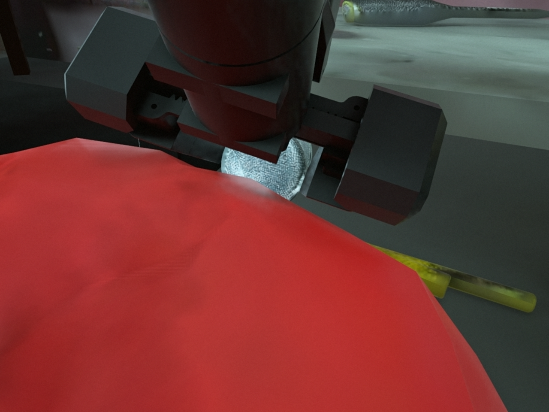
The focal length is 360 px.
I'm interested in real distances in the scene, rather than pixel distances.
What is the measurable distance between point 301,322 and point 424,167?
9.4 cm

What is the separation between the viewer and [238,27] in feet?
0.317

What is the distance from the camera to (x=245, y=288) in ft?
0.372

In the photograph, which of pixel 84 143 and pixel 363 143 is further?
pixel 84 143

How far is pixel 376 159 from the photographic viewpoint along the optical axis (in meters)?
0.163

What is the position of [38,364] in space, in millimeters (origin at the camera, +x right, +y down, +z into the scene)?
(-61, 41, 94)

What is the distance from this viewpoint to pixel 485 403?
0.123 metres

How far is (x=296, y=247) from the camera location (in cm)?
13.1

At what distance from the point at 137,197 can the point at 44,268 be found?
0.161 feet

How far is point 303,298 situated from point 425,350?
1.72 inches

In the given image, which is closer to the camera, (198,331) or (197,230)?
(198,331)

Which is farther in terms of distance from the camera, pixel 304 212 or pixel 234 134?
pixel 304 212

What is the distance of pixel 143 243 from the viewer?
0.149 m

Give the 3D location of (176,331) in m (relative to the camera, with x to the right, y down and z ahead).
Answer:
(-0.026, 0.034, 0.098)

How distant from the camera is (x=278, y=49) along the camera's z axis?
109 mm

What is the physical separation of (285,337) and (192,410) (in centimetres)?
3.1

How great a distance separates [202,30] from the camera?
0.324ft

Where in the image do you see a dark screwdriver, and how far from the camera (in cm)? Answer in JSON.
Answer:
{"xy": [374, 17], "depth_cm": 35.5}
